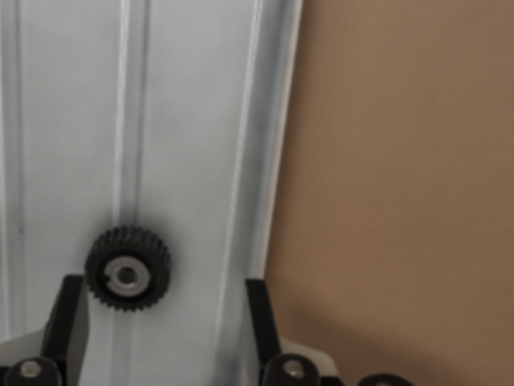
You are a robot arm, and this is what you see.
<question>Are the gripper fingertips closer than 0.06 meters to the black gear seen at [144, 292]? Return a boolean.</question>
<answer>True</answer>
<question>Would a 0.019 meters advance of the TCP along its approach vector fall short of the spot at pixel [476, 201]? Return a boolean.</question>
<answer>True</answer>
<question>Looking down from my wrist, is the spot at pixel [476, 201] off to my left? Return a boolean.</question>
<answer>False</answer>
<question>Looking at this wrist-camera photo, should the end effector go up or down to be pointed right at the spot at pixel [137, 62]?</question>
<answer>Up.</answer>
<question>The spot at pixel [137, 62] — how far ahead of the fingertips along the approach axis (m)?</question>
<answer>0.048 meters.</answer>
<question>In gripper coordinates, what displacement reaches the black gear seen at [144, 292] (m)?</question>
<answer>Left: 0.009 meters / down: 0.023 meters / forward: 0.038 meters.</answer>
